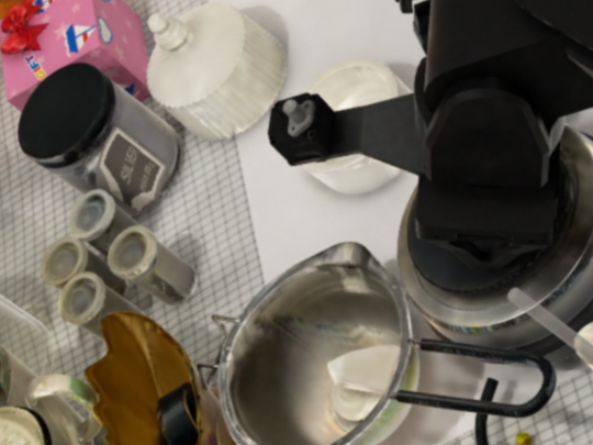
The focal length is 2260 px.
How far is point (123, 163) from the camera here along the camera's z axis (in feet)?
4.685

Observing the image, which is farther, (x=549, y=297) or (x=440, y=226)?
(x=549, y=297)

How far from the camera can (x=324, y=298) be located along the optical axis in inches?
50.55

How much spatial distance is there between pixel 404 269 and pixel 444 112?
229 millimetres

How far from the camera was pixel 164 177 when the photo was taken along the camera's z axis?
1453 mm

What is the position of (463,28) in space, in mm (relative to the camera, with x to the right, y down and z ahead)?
(74, -86, 999)

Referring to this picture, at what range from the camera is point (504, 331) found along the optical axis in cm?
117.7

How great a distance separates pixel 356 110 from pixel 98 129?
0.337 metres

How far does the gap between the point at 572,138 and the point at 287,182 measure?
10.00 inches

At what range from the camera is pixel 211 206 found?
1.433 metres

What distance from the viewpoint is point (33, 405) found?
1.331m

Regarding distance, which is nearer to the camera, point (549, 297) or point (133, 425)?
point (549, 297)

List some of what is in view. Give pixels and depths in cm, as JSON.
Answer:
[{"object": "metal pot", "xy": [287, 420], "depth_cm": 127.9}, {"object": "off-white ribbed cylinder", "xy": [224, 74], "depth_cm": 141.3}]

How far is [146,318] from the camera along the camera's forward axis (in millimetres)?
1327

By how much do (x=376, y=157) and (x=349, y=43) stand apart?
0.345 m

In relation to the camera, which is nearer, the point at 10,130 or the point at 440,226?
the point at 440,226

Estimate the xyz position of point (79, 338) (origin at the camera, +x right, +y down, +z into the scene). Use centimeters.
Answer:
(-13.9, 7.5, 144.8)

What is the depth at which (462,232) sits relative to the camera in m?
1.075
